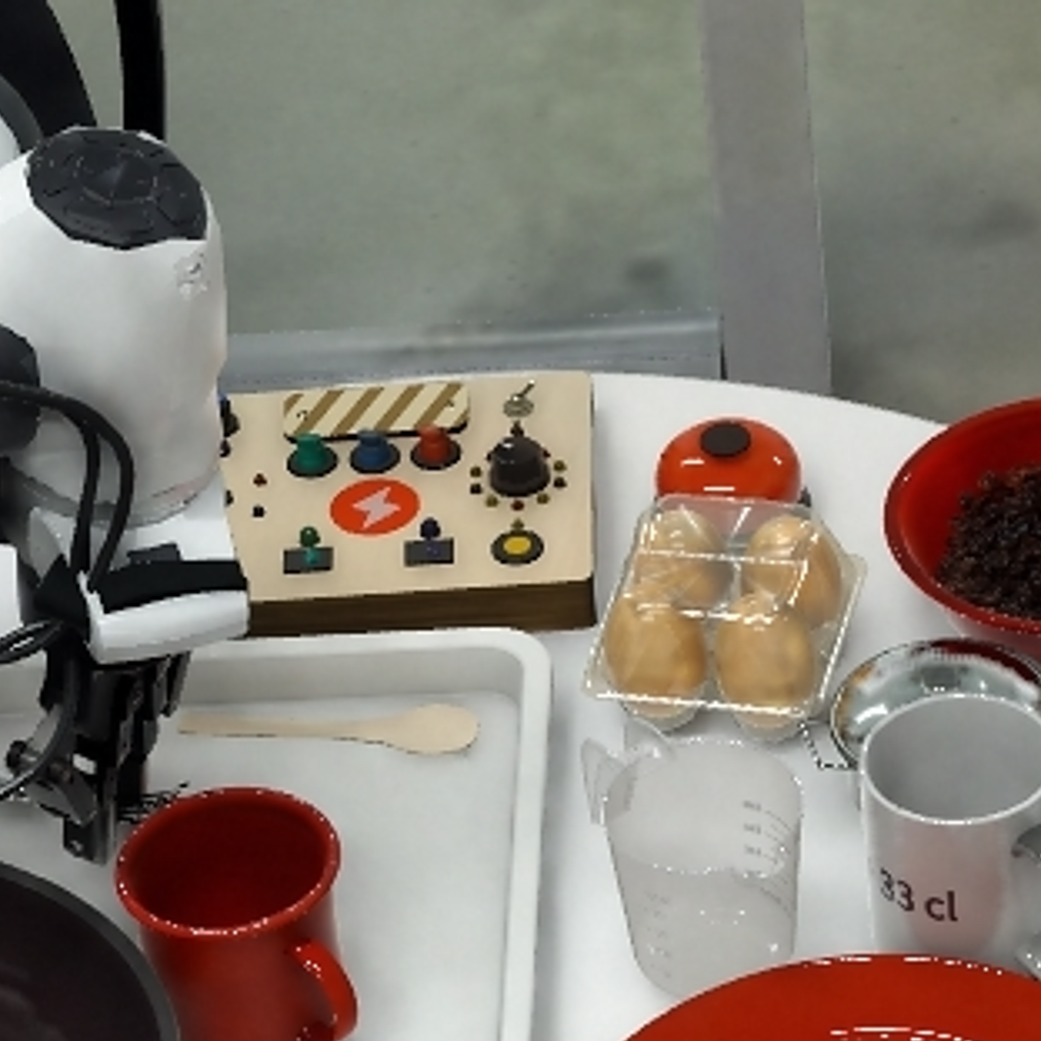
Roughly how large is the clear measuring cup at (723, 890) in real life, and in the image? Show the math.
Actual span: about 10.0 cm
Edge pixels: (676, 741), (750, 973)
Span in pixels = sqrt((750 - 676)^2 + (973 - 741)^2) = 244 px
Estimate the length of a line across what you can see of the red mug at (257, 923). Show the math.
Actual span: about 8.0 cm
Edge pixels: (140, 936), (336, 915)
Span in pixels = sqrt((336 - 140)^2 + (936 - 915)^2) = 197 px
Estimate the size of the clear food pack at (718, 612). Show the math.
Actual span: about 10.1 cm
Edge pixels: (617, 579), (840, 653)
Span in pixels = sqrt((840 - 617)^2 + (653 - 579)^2) = 235 px
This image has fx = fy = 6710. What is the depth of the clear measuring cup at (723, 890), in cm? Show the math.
Depth = focal length * actual span / span in pixels = 6710 * 10.0 / 244 = 275.0 cm
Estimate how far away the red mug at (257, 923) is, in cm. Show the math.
Depth = focal length * actual span / span in pixels = 6710 * 8.0 / 197 = 272.5 cm
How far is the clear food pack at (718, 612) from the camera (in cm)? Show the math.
Depth = focal length * actual span / span in pixels = 6710 * 10.1 / 235 = 288.4 cm
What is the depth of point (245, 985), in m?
2.702
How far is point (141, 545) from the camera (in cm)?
262.0
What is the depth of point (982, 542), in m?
2.902
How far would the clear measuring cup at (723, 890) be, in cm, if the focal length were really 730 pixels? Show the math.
Depth = focal length * actual span / span in pixels = 730 * 10.0 / 244 = 29.9 cm
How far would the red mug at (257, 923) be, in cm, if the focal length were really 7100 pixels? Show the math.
Depth = focal length * actual span / span in pixels = 7100 * 8.0 / 197 = 288.3 cm
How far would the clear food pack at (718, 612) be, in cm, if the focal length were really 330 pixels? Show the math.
Depth = focal length * actual span / span in pixels = 330 * 10.1 / 235 = 14.2 cm
